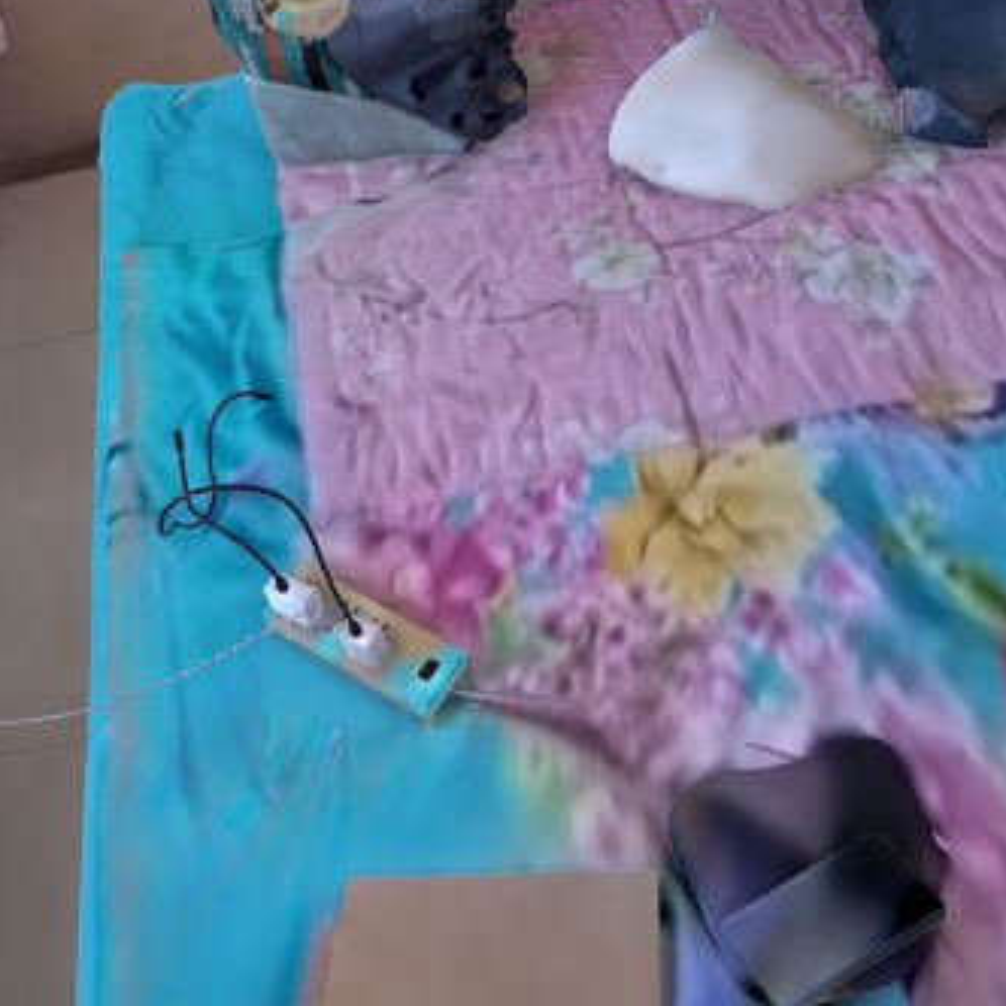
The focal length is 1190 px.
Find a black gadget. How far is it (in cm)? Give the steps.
Position in the image: (852, 886)
Opposite edges: (703, 912), (933, 835)
Size in pixels = √((933 − 703)² + (912 − 835)²) = 243 px
True size ≈ 17.4 cm
Distance from the camera = focal length × true size ÷ size in pixels = 1190 × 17.4 ÷ 243 = 85.2 cm
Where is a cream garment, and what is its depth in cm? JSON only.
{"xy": [771, 153], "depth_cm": 127.0}
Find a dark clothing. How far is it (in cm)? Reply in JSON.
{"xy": [453, 43], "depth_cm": 136.1}
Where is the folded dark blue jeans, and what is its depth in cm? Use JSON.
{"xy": [974, 10], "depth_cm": 133.2}
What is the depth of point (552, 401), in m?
1.179
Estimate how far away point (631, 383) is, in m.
1.168
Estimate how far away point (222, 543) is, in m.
1.142
